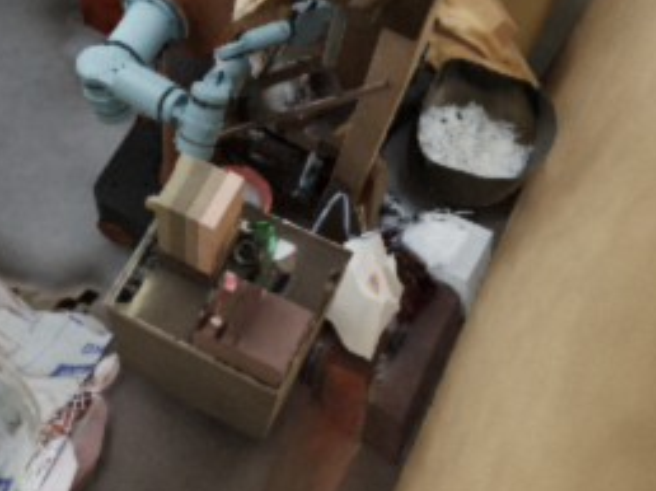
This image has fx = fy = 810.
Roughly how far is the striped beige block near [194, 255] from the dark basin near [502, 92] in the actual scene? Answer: 1.18 meters
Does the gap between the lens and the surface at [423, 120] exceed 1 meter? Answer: Yes
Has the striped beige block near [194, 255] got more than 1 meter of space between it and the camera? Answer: Yes
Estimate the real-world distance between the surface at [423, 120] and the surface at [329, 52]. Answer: 0.73 meters
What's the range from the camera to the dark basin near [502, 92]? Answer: 2.38 meters
